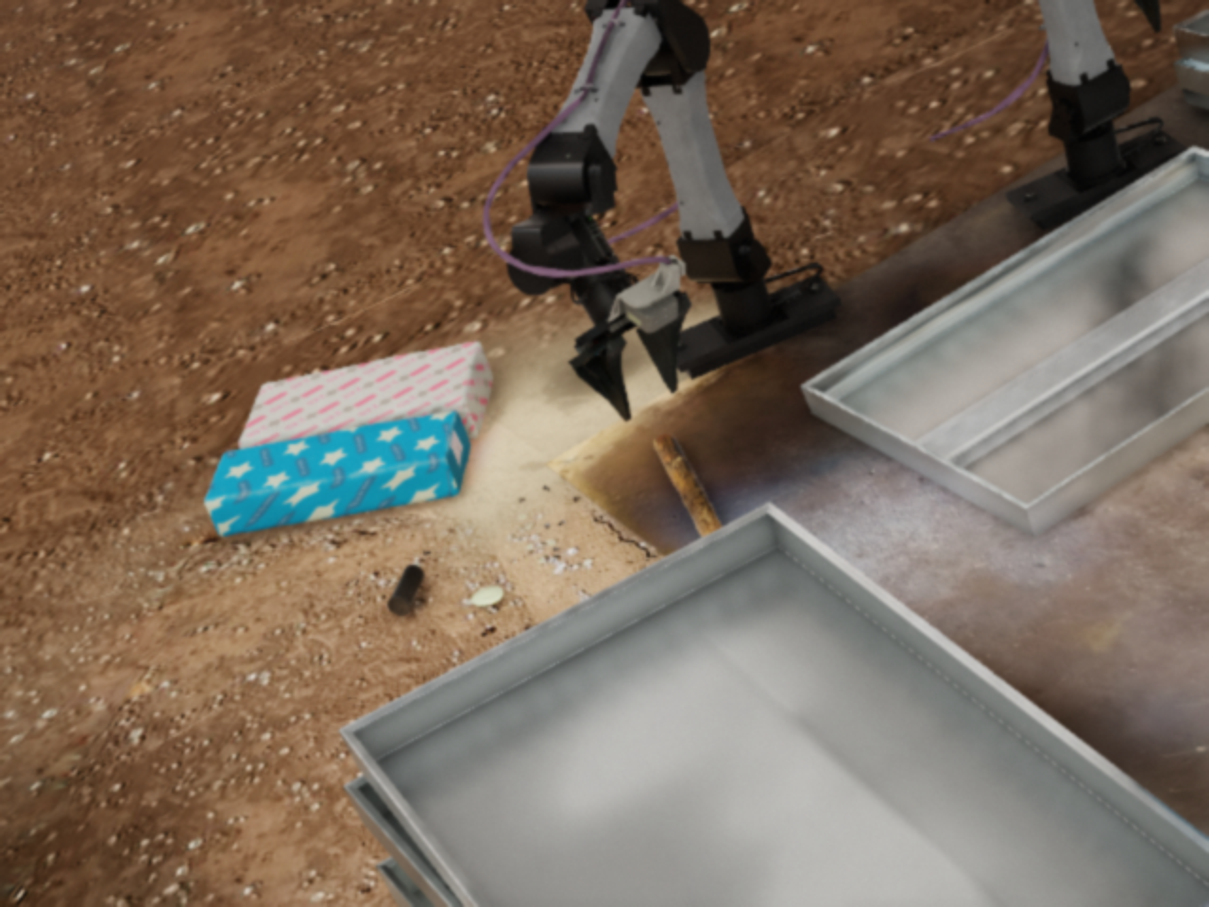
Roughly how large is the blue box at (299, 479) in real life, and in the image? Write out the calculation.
Physical size ≈ 31.1 cm
Opposite edges: (206, 497), (470, 449)
Size in pixels = √((470 − 206)² + (497 − 449)²) = 268 px
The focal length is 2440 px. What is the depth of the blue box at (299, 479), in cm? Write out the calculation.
Distance = focal length × physical size ÷ size in pixels = 2440 × 31.1 ÷ 268 = 283.1 cm
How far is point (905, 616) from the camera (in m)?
1.774
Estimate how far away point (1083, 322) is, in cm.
271.6
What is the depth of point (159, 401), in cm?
323.1
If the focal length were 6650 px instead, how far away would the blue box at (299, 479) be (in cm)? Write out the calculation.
Distance = focal length × physical size ÷ size in pixels = 6650 × 31.1 ÷ 268 = 771.7 cm
